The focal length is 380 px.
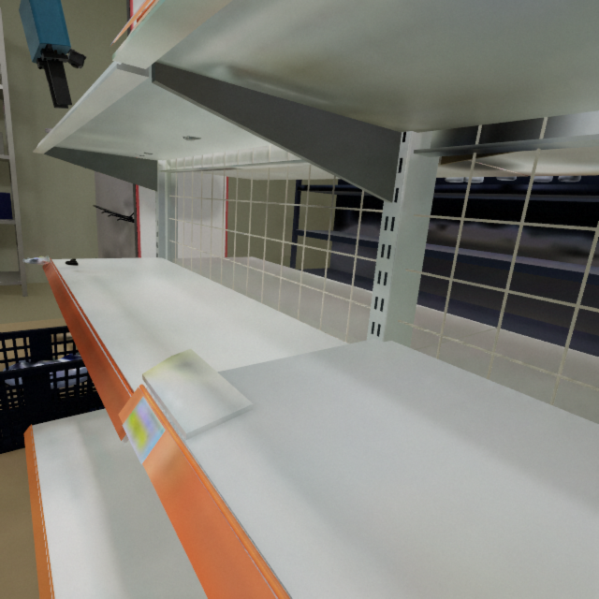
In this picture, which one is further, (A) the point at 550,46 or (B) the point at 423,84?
(B) the point at 423,84

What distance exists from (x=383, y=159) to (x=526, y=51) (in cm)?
22.1

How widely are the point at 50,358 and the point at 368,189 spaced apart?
142.2 cm

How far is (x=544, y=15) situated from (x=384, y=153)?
10.11 inches

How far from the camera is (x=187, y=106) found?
431mm

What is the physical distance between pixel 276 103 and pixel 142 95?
0.168 m

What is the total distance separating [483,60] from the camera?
22.2 cm

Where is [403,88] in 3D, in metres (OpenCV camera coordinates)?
(0.077, -0.156, 0.282)

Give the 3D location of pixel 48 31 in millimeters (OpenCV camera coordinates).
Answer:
(-414, -442, 627)

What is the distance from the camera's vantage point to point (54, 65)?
676mm

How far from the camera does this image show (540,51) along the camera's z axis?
0.674 ft

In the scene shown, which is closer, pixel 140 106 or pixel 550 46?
pixel 550 46

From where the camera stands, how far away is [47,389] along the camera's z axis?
112.2 centimetres

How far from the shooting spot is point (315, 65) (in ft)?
0.825

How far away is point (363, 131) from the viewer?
0.398m

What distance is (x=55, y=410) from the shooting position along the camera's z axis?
115.8 centimetres

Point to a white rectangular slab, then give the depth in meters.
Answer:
(198, 393), 0.305 meters

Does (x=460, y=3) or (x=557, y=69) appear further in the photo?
(x=557, y=69)
